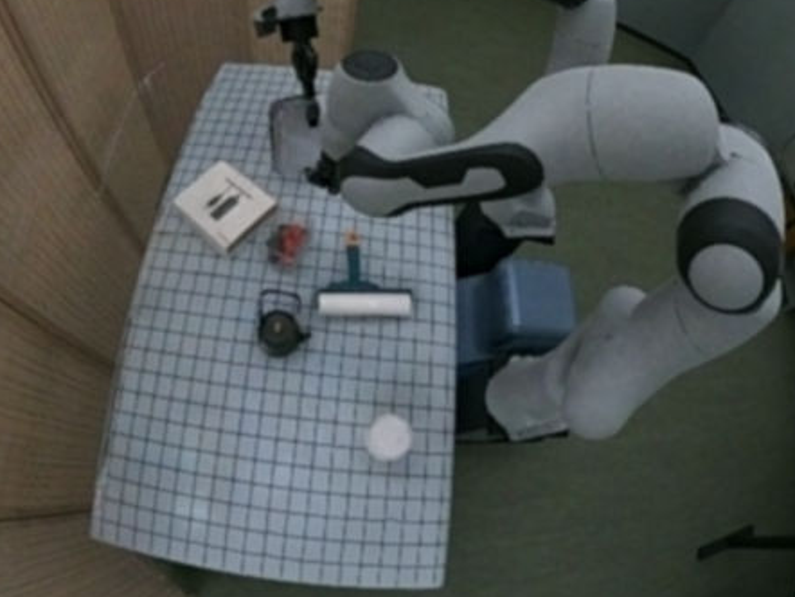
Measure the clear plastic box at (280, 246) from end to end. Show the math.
Physical span ≈ 13.2 cm
Edges: (271, 266), (298, 212)
Span in pixels = √((298 - 271)² + (266 - 212)²) = 60 px
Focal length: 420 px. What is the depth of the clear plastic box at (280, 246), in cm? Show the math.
Depth = focal length · physical span / span in pixels = 420 · 13.2 / 60 = 92.4 cm
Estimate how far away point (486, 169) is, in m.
0.36
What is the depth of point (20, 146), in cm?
70.6
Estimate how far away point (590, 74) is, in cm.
28.2
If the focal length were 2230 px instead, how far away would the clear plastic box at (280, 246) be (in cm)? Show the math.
Depth = focal length · physical span / span in pixels = 2230 · 13.2 / 60 = 490.6 cm
